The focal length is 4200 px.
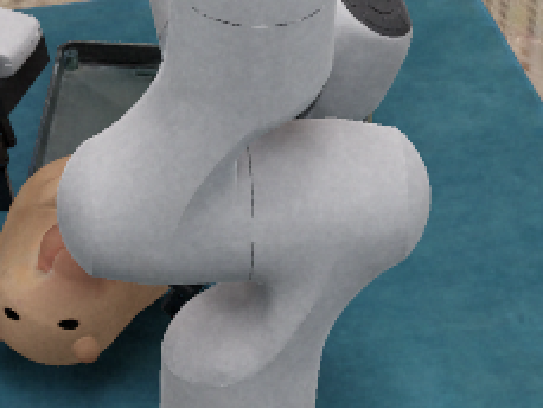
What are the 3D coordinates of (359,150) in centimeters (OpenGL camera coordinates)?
(6.0, 3.6, -286.0)

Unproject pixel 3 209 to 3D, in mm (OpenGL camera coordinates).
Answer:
(-217, -5, -3400)

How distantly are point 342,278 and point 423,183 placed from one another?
85mm

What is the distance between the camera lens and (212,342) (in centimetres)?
292.3

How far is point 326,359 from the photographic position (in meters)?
3.328

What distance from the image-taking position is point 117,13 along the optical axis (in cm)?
374.7

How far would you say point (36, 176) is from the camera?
3.339m

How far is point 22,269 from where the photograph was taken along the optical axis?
3.255 meters

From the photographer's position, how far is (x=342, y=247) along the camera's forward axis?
2859 millimetres

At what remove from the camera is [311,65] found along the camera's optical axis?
276.9cm

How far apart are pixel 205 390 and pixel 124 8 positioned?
88.9 cm

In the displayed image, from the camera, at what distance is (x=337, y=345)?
3344mm

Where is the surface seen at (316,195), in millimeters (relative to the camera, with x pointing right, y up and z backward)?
(31, 6, -2845)

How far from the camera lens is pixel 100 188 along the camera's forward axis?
111.64 inches
